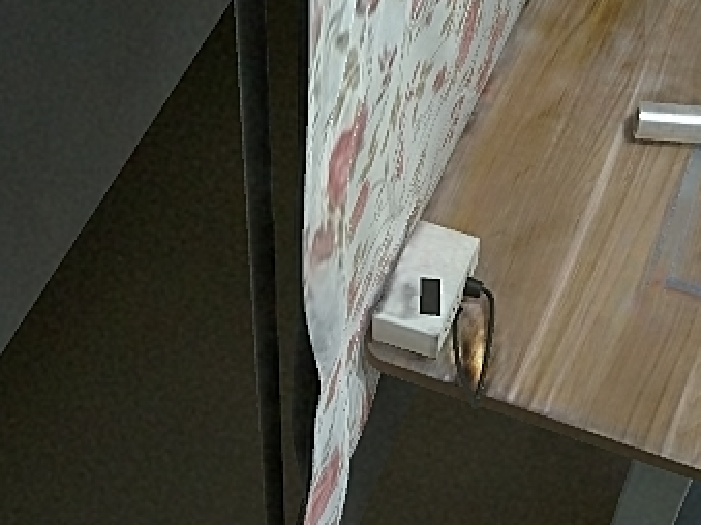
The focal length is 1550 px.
how far past the long silver cylinder at <648, 122> is the point at <575, 470>, depth-wise
Report lengths in meters. Just the number.
0.75

What distance separates the point at <418, 116> from the long silver cylinder at <648, 122>? Report lengths in meters. Just the number.
0.40

Depth-wise, which is further back, the point at <631, 426> or the point at <222, 257>?
point at <222, 257>

Is the point at <94, 292> less than 4.9 m from the camera? Return a boolean.
true

Depth of the point at <77, 238> from the viewer? Report lengths in meters. Just the number.
2.82

The point at <313, 255> vs the point at <418, 116>: is the first one nearer the camera? Return a boolean.
true

